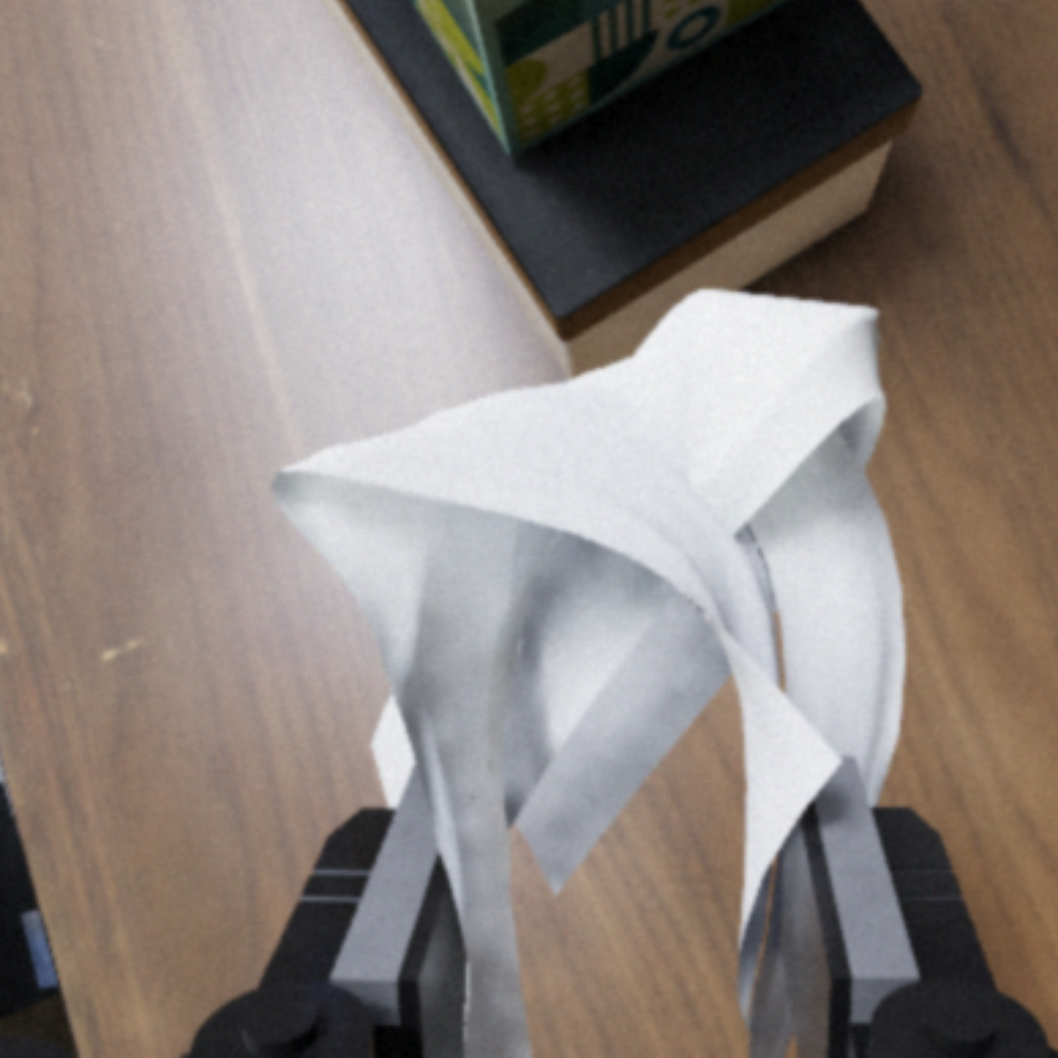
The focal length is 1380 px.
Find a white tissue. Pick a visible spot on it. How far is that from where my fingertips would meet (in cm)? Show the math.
Where the fingertips would meet: pixel (635, 874), depth ≈ 13.4 cm
White tissue: pixel (612, 633), depth ≈ 14.0 cm
Ahead = object depth - fingertip depth = 14.0 - 13.4 = 0.6 cm
Right of the fingertips ≈ -0.2 cm
Down from the fingertips ≈ -2.3 cm
Straight-line distance = √(ahead² + right² + down²) = √(0.6² + (-0.2)² + (-2.3)²) = 2.4 cm
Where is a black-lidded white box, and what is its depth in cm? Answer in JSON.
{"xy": [748, 94], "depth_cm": 35.4}
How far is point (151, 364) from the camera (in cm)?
42.8
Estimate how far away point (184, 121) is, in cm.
44.0
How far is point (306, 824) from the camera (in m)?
0.406
